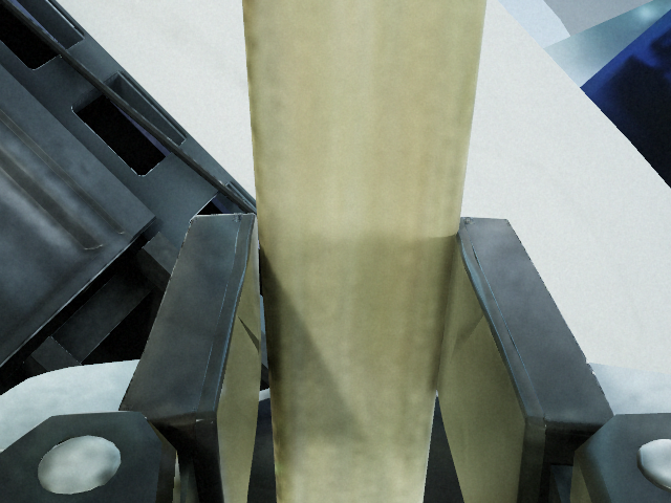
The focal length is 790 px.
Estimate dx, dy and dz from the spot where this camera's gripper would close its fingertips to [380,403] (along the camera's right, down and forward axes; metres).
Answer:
(0.004, 0.013, 0.000)

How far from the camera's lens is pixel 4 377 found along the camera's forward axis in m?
0.301

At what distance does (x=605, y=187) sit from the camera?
56.8 cm

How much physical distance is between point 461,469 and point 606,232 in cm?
49.9

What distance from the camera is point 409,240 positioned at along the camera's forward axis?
8.2 centimetres

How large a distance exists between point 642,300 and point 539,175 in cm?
10.9

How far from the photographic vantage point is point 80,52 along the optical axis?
32.6cm

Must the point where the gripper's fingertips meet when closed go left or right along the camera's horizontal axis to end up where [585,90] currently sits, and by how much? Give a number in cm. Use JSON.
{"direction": "right", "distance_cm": 27.6}

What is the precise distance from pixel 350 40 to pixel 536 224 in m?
0.450

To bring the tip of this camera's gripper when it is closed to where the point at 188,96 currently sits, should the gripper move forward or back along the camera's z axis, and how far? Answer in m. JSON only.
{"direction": "forward", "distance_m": 0.292}

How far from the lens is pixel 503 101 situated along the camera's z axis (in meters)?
0.540

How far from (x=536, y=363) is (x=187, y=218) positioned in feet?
0.895

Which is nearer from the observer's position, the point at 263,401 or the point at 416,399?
the point at 416,399

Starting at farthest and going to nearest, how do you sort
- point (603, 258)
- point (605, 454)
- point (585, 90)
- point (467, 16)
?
1. point (585, 90)
2. point (603, 258)
3. point (467, 16)
4. point (605, 454)

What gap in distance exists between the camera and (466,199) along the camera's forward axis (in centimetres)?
47.4

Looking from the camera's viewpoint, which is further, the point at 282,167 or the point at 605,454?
the point at 282,167

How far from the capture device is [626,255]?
548mm

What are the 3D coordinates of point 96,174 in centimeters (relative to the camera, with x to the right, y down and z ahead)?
(-9.2, -3.0, 30.1)

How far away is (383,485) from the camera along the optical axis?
0.329 feet

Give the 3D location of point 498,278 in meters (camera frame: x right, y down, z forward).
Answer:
(0.015, 0.003, 0.074)

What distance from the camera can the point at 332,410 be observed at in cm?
9.4

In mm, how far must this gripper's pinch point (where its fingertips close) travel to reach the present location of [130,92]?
272

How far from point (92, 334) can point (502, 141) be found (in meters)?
0.318

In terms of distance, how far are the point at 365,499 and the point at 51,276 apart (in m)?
0.211

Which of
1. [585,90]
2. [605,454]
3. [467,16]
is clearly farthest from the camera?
[585,90]

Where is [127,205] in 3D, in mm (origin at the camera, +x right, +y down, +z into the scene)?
(-81, -18, 303)

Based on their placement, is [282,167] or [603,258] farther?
[603,258]
